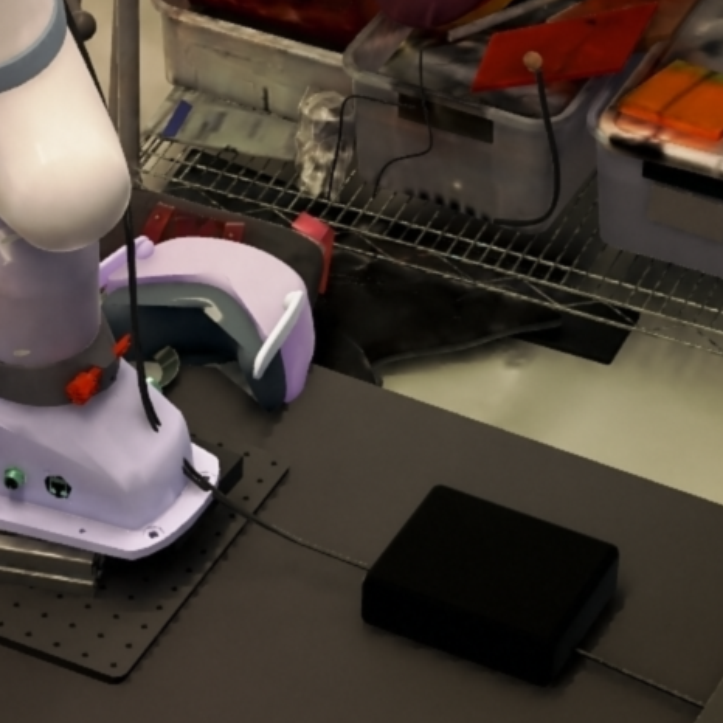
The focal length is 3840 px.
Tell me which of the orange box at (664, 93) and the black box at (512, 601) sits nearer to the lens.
The black box.
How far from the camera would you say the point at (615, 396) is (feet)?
14.6 feet from the camera.
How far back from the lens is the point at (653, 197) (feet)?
14.3 feet, roughly.
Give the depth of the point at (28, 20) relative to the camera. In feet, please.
9.3 feet or so.
